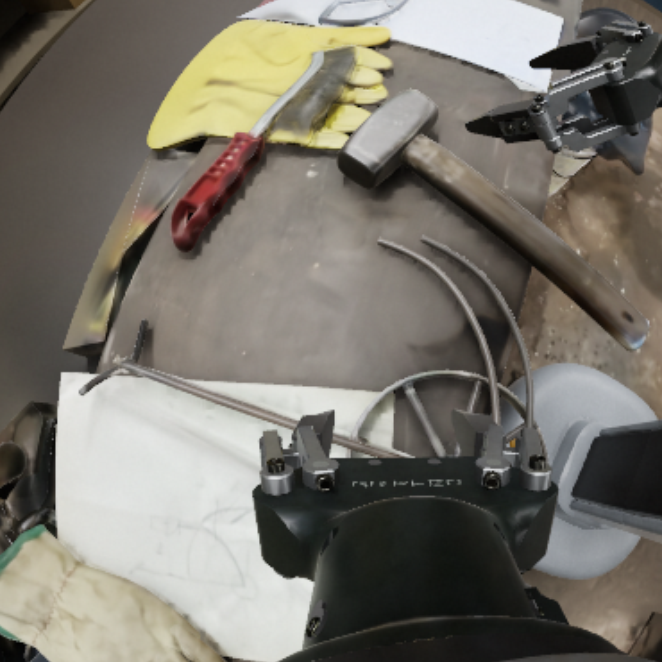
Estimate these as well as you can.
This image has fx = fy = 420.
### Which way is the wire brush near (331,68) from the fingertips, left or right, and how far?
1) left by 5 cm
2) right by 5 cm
1

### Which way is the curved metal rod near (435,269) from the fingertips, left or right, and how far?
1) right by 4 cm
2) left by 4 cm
1

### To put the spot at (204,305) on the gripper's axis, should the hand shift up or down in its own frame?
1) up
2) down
1

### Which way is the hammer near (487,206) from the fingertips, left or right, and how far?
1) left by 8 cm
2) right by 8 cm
2

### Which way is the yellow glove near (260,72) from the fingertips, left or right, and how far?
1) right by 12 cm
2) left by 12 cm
2

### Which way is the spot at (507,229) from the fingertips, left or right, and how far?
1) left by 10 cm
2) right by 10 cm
2

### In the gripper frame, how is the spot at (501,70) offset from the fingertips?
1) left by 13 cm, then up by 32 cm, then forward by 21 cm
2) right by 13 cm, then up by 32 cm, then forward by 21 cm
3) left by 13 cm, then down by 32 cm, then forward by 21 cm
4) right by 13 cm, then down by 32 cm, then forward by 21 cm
2

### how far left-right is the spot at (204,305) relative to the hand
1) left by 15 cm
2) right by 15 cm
1

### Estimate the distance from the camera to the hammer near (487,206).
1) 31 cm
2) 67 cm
1

